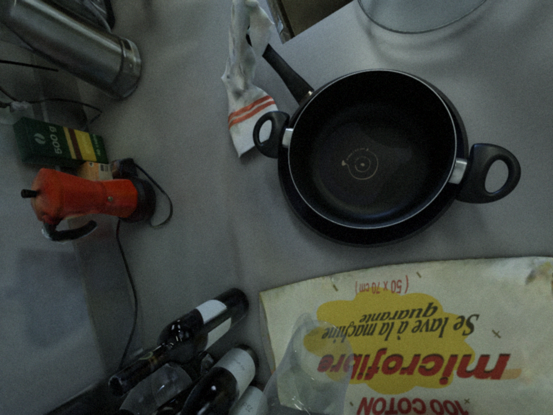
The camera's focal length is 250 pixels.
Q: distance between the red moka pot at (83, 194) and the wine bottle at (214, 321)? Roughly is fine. Approximately 38 centimetres.
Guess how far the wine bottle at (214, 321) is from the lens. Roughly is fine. Roughly 46 centimetres.
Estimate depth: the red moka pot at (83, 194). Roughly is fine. The depth is 53 centimetres.
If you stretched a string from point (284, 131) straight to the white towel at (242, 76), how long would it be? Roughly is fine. Just about 17 centimetres.
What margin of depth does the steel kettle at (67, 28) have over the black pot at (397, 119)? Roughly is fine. by 8 centimetres
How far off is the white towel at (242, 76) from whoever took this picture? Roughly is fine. Close to 51 centimetres.
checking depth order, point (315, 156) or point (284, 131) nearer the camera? The nearer one is point (284, 131).
